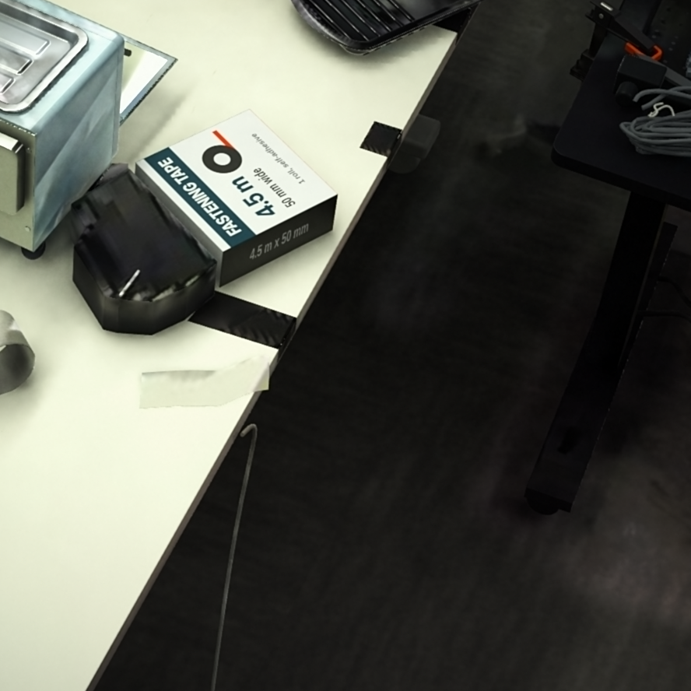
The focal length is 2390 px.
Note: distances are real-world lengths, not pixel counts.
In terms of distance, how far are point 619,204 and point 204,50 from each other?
1182 millimetres

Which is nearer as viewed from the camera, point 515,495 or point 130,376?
point 130,376

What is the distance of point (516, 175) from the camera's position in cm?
383.2

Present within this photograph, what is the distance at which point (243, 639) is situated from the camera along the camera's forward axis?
125.70 inches

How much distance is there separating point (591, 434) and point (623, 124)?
0.67m

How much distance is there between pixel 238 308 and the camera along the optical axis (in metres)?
2.54

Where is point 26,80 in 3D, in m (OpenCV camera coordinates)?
(-0.328, -0.272, 2.452)

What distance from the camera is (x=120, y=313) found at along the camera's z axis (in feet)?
8.13

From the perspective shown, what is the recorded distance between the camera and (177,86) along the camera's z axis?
9.056ft

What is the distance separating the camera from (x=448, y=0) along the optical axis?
9.545 ft

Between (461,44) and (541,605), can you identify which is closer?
(541,605)

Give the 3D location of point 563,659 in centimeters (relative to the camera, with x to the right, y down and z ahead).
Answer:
(29.5, 42.4, 322.7)

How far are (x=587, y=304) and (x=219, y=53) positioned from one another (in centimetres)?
104.1

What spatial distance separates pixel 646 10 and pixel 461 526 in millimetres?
790

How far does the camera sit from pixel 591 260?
146.68 inches

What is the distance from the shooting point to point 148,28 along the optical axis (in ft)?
9.25

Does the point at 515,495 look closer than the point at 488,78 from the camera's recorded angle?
Yes

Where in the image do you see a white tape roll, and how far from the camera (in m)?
(10, 358), 2.454 m
